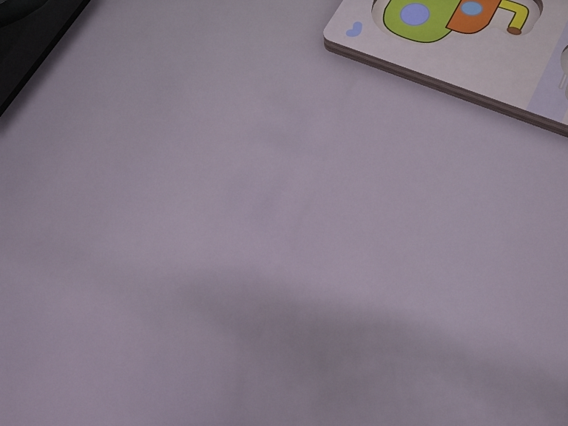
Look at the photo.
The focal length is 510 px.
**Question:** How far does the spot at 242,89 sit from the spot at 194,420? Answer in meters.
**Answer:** I'd say 0.108 m.

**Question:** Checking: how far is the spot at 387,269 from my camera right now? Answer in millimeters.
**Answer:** About 147 mm.

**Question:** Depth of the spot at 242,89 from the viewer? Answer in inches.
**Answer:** I'd estimate 7.0 in.

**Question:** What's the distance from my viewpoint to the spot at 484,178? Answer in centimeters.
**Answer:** It's 15.5 cm away.

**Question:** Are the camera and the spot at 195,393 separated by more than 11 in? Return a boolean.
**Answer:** False

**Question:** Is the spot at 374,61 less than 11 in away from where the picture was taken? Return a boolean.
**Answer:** True

